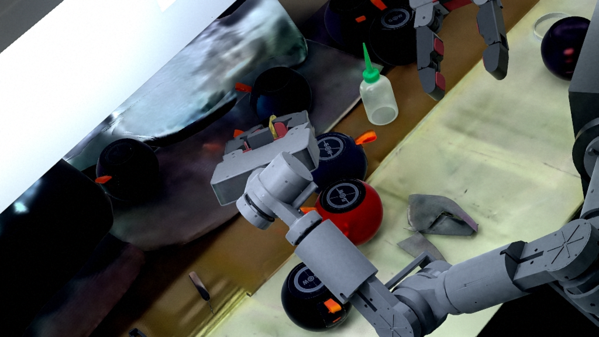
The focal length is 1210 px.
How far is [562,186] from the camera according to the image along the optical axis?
228.9cm

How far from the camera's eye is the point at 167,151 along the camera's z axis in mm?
2644

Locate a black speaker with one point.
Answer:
(129, 164)

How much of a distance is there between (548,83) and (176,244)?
826mm

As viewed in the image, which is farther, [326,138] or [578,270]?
[326,138]

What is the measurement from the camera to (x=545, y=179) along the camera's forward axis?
91.07 inches

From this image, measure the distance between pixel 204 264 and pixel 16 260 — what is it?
0.359m

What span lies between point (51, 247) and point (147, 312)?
0.225m

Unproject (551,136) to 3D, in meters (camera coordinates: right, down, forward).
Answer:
(0.495, -0.063, 2.386)

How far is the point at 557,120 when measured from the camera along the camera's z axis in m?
2.411

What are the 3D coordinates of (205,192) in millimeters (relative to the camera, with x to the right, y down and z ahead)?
(-196, 49, 2523)

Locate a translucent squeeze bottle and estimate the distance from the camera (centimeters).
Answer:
(381,109), 248.3 centimeters

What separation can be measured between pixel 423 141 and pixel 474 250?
31.7 cm

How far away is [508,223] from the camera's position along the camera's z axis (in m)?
2.263

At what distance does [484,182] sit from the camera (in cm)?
234.8

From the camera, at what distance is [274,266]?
2.328 meters

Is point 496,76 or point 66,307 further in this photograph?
point 66,307

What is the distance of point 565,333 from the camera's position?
10.226 ft
